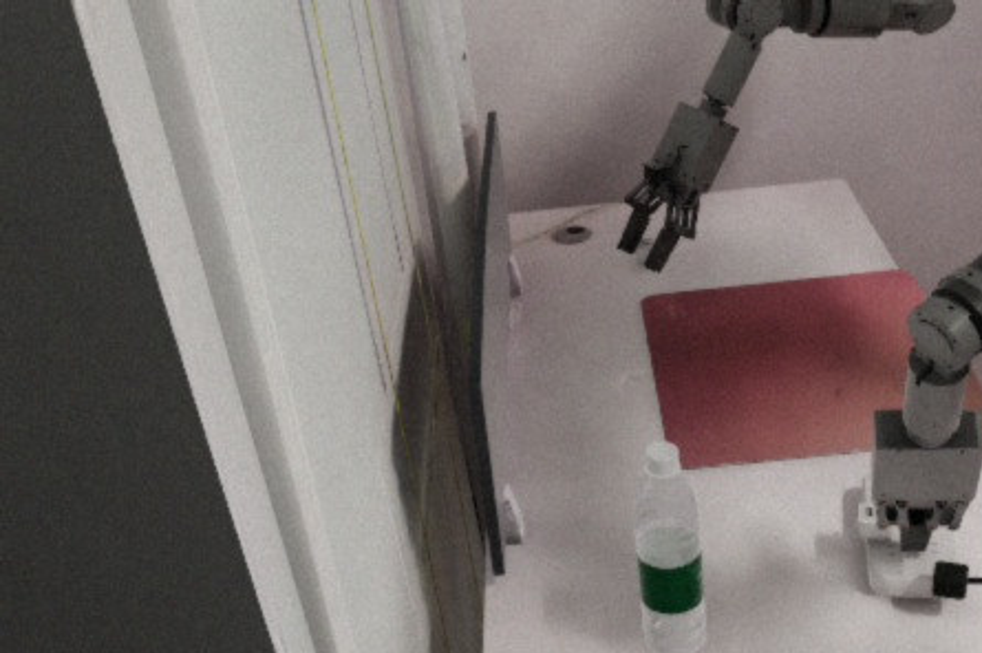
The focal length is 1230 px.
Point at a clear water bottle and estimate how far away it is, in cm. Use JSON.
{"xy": [669, 504], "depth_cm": 108.5}
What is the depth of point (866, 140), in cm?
222.5
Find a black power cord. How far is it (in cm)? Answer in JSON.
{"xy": [956, 587], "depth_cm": 115.7}
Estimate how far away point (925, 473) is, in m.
1.073
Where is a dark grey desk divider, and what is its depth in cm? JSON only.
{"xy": [484, 279], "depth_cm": 135.5}
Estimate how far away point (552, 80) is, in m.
2.142
